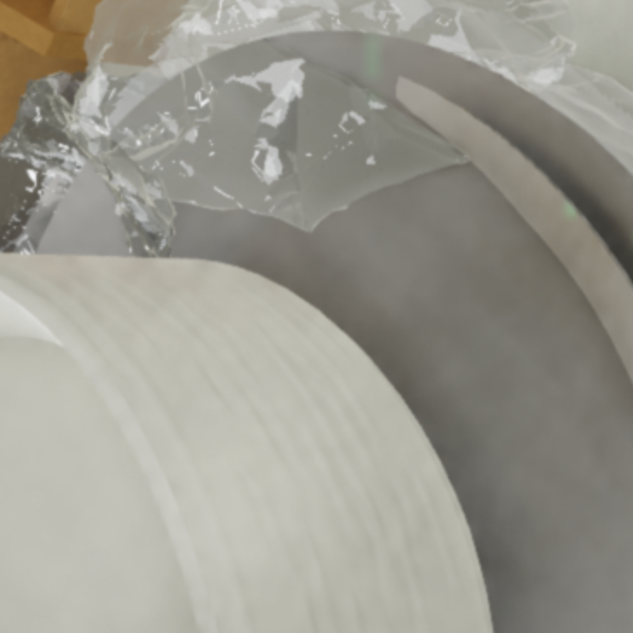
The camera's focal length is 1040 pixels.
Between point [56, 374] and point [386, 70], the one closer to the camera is point [56, 374].
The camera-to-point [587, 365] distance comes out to 0.208 m.
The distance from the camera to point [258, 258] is 0.271 m.
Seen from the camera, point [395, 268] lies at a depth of 0.241 m.
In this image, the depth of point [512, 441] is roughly 0.222 m.
